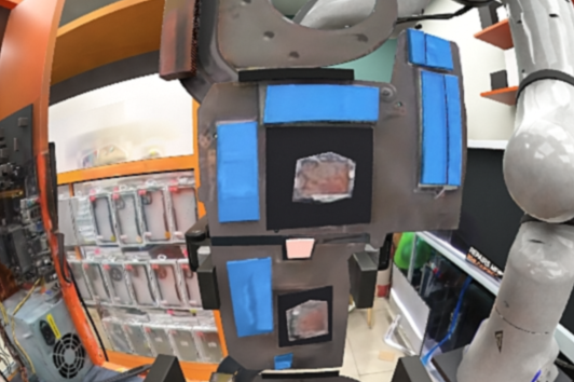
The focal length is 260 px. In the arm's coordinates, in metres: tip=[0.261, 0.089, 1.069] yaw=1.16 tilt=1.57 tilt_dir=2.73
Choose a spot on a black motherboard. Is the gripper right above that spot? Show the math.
Black motherboard: pixel (12, 219)
Spot straight below the gripper: below the picture
Error right in the picture ≈ -0.421 m
Error up in the picture ≈ 0.144 m
Picture right, in the arm's axes = (cos(yaw), sin(yaw)) = (cos(1.16), sin(1.16)) = (0.399, 0.917)
Picture up, in the arm's axes = (-sin(yaw), cos(yaw)) = (-0.917, 0.399)
Move = error right × picture right + error up × picture up = -0.421 × (0.399, 0.917) + 0.144 × (-0.917, 0.399) = (-0.300, -0.329) m
Goal = tip + move = (0.261, 0.089) + (-0.300, -0.329) = (-0.039, -0.240) m
Length of the move = √((-0.300)² + (-0.329)²) = 0.445 m
Lined up (within 0.02 m)? 0.445 ≥ 0.02, so no
